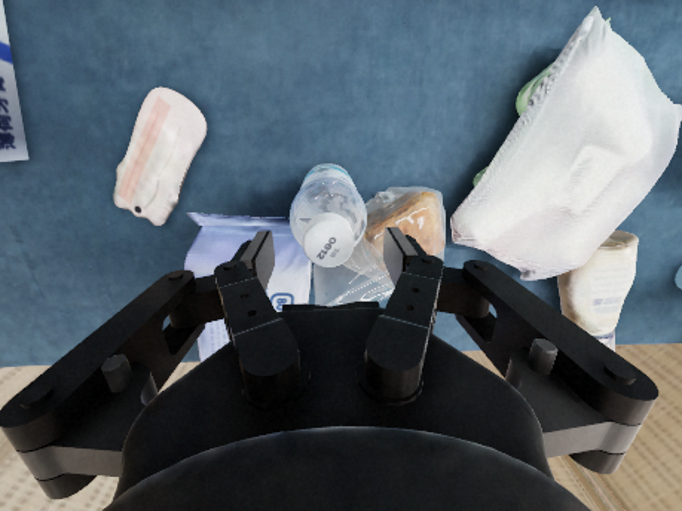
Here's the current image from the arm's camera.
**Width across the translucent plastic bag at (606,98), please.**
15 cm

**Where along the depth axis is the translucent plastic bag at (606,98), counting from the camera?**
23 cm

